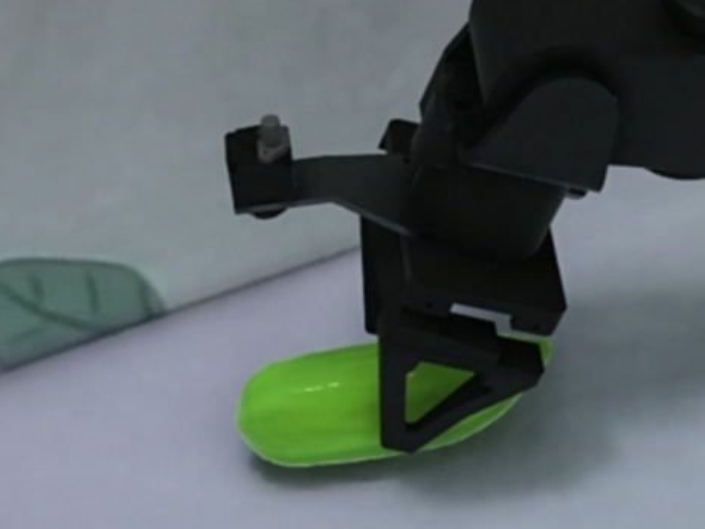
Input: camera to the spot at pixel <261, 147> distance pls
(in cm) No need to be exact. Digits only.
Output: 112
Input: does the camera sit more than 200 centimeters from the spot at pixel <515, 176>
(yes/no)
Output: No
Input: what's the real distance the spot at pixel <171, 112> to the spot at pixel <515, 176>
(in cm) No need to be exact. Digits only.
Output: 19
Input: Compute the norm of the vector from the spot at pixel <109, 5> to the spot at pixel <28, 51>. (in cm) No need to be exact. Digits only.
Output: 4
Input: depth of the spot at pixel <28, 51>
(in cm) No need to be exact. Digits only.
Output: 120
